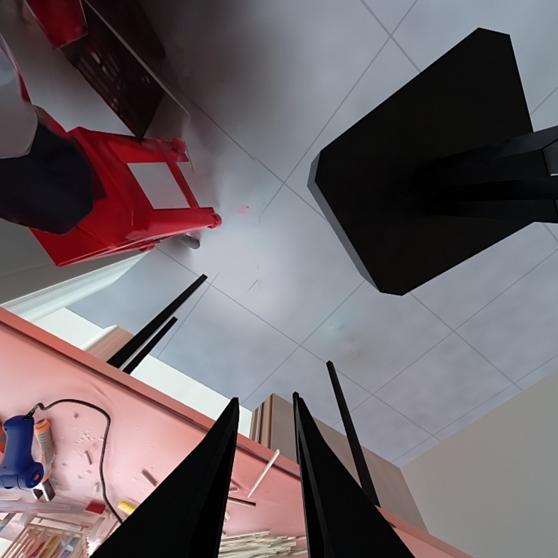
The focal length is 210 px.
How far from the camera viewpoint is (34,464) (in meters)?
0.308

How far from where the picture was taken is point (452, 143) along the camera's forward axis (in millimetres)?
641

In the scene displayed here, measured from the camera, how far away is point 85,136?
18.71 inches

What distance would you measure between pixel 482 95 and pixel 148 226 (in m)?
1.006

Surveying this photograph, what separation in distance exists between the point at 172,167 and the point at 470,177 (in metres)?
0.873

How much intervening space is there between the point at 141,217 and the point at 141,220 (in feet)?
0.040

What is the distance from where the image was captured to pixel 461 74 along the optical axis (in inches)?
23.05

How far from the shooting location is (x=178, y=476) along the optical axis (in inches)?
2.65

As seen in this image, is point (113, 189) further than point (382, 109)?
No

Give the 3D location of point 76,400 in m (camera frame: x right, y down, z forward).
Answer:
(-0.280, 0.167, 0.284)

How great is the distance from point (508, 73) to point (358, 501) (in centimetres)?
102.5

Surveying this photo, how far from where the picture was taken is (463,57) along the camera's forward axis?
1.880 ft

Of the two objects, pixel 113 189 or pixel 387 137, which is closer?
pixel 113 189

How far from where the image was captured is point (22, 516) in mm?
365

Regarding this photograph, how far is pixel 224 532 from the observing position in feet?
1.372

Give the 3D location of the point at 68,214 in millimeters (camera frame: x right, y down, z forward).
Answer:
(-449, -137, 442)

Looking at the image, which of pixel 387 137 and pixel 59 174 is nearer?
pixel 59 174
